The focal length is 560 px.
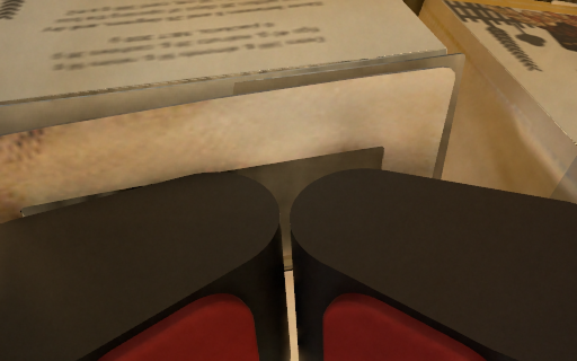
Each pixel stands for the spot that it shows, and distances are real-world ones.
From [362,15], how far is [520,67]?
6.2 cm

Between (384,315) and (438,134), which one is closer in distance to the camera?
(384,315)

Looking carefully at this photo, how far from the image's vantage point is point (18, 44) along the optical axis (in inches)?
4.66

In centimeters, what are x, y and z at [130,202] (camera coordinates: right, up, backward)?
(-2.7, -0.4, -9.6)

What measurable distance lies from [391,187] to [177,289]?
0.130 ft

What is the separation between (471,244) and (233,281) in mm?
36

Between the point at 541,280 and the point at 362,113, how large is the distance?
4.2 cm

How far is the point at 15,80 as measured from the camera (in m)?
0.106

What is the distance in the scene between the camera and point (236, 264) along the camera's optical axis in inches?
3.30

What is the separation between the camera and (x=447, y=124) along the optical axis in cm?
12.0

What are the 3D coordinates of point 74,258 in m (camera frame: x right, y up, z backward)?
(-0.033, -0.012, -0.086)

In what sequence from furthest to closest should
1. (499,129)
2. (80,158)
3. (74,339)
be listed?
(499,129) > (80,158) > (74,339)

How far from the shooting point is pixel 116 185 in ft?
0.333

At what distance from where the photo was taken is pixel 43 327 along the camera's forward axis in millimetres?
76

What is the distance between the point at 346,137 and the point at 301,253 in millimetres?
29

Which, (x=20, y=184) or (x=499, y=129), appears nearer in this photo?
(x=20, y=184)

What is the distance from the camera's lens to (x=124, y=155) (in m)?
0.097

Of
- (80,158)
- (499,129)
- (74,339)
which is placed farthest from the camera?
(499,129)

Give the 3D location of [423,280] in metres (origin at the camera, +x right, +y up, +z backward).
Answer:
(0.019, -0.014, -0.080)

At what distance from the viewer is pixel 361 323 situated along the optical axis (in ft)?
0.265

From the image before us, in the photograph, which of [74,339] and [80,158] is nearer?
[74,339]

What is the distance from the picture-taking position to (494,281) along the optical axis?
0.259ft

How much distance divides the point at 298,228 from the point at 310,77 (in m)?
0.032
